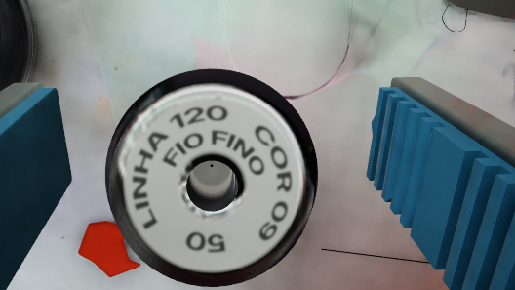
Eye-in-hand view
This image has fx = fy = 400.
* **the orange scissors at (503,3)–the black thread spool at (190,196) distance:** 18 cm
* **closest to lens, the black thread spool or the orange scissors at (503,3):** the black thread spool
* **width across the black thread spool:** 3 cm
